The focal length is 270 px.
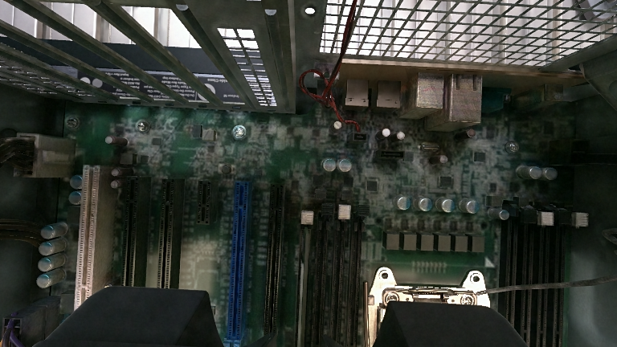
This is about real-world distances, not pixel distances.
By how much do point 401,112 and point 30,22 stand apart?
257mm

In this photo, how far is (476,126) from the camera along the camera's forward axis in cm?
17.3

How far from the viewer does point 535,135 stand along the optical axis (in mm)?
175

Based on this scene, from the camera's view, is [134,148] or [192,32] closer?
[192,32]

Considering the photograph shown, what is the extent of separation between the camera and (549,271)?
0.17 m

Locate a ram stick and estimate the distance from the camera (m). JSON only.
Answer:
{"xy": [303, 267], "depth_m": 0.145}

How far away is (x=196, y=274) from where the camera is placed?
16.7cm

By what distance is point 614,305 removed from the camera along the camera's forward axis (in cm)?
15.3

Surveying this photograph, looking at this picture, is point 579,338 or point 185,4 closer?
point 185,4

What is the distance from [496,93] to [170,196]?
19.8cm

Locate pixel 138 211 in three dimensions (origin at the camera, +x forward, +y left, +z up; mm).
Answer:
(156, 96, -22)

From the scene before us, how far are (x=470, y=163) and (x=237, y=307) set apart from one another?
16.5 cm

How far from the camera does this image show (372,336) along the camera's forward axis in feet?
0.55

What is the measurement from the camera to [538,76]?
14.1 centimetres

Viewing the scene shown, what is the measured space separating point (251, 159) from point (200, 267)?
73 millimetres

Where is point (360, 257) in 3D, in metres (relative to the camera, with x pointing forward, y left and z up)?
(0.163, -0.031, -0.050)

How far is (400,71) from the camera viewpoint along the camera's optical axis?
0.14 metres
